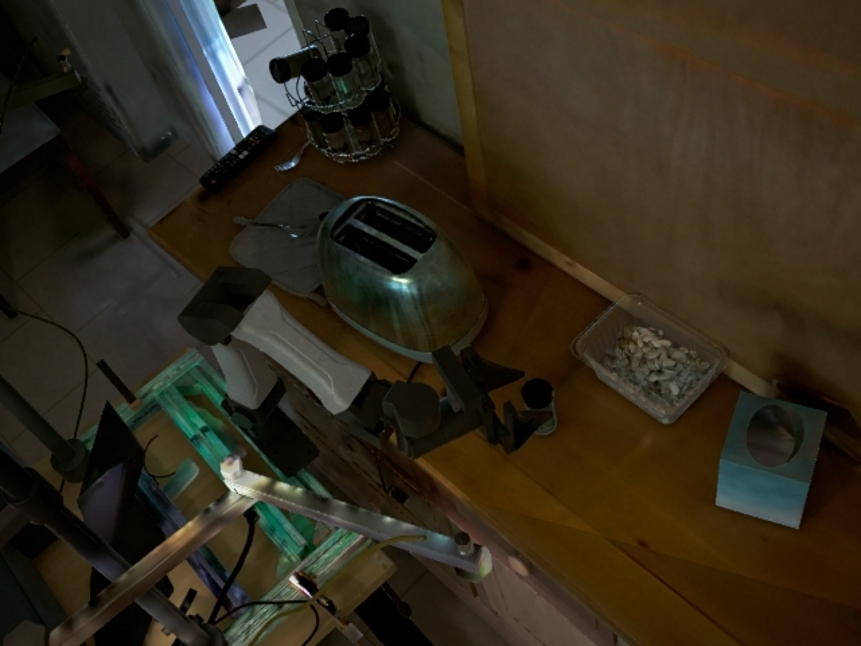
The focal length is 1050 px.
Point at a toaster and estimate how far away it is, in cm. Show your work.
Pixel: (401, 268)
Edge pixels: (320, 225), (479, 332)
Span in the image = sqrt((479 - 320)^2 + (332 - 225)^2) = 192 px
Physical span ≈ 29.6 cm
Depth = focal length * physical span / span in the image = 1050 * 29.6 / 192 = 161.9 cm
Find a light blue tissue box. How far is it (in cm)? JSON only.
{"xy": [771, 462], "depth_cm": 145.2}
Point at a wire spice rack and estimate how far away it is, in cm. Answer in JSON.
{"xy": [357, 156], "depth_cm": 194.1}
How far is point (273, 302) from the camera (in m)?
1.358
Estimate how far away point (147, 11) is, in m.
2.755
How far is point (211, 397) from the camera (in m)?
1.812
